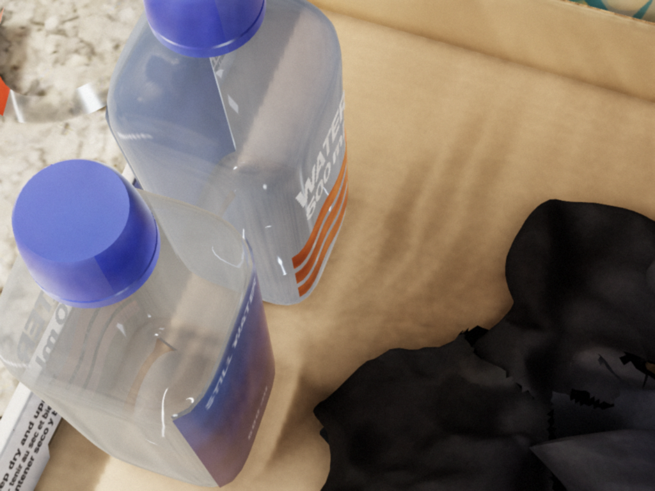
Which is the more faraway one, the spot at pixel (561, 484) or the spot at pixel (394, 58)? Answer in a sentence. Of the spot at pixel (561, 484) and the spot at pixel (394, 58), the camera is farther from the spot at pixel (394, 58).
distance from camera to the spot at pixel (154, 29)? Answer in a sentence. The z-distance from the camera to the spot at pixel (154, 29) is 9.5 in.
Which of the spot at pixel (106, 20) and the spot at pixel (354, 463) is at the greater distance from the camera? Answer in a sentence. Of the spot at pixel (106, 20) and the spot at pixel (354, 463), the more distant from the viewpoint is the spot at pixel (106, 20).
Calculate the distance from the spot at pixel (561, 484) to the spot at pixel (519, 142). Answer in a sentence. The spot at pixel (561, 484) and the spot at pixel (519, 142) are 5.8 in apart.
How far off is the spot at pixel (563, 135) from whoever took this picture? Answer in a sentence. From the lens, the spot at pixel (563, 135) is about 16.3 in away.
